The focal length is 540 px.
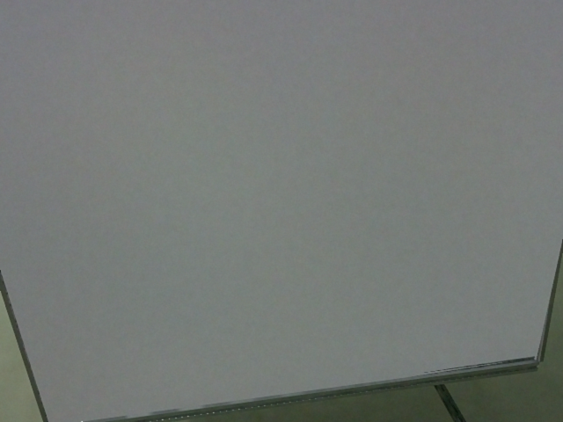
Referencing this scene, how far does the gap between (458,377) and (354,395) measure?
10.66 inches

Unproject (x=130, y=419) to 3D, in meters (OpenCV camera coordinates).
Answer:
(-0.349, 0.483, 1.239)

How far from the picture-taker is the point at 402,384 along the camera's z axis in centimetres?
132.5

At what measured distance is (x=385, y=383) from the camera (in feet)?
4.28

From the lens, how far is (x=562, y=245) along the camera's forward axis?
1.25 metres

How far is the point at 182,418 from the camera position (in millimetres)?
1259

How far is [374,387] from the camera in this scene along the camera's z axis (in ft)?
4.28

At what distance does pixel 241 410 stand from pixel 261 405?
0.161 ft

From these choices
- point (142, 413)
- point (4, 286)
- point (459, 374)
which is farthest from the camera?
point (459, 374)

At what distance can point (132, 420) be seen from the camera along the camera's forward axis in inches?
48.84

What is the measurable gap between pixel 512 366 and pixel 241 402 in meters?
0.68

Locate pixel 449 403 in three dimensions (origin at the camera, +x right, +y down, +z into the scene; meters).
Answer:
(0.619, 0.709, 1.968)

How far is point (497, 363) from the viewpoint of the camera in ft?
4.46

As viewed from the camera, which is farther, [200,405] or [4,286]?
[200,405]

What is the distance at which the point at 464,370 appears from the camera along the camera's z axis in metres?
1.33

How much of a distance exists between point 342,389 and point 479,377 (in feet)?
1.16

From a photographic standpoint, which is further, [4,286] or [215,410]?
[215,410]

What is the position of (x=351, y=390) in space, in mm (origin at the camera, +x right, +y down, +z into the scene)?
(170, 436, 1299)

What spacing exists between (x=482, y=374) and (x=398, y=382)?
224mm

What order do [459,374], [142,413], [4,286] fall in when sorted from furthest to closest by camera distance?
1. [459,374]
2. [142,413]
3. [4,286]

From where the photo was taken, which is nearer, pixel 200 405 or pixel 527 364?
pixel 200 405

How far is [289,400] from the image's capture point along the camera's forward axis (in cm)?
129.3

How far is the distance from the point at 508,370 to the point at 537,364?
71mm
